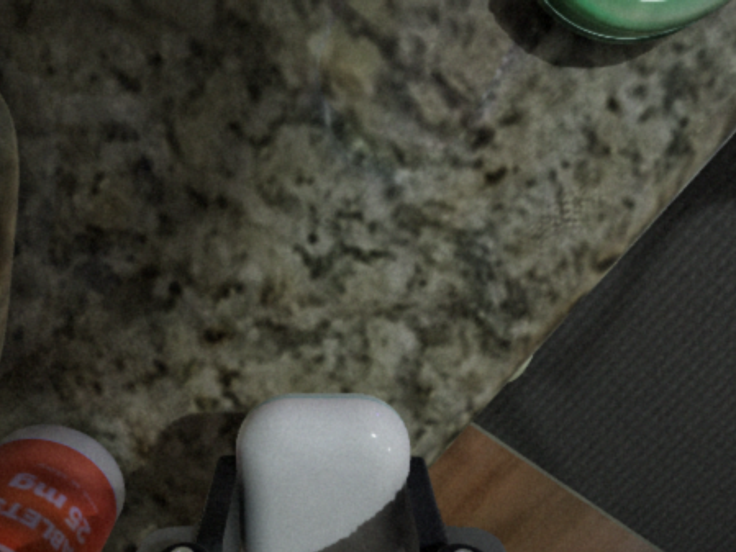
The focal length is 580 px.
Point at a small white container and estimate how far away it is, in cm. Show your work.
Position in the image: (317, 511)
Opposite edges: (238, 497), (404, 497)
Span in the image = 404 - 238 = 166 px
True span: about 4.2 cm
Distance = focal length * true span / span in the image = 580 * 4.2 / 166 = 14.7 cm
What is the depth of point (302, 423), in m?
0.140
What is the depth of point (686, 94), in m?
0.172
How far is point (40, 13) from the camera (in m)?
0.165
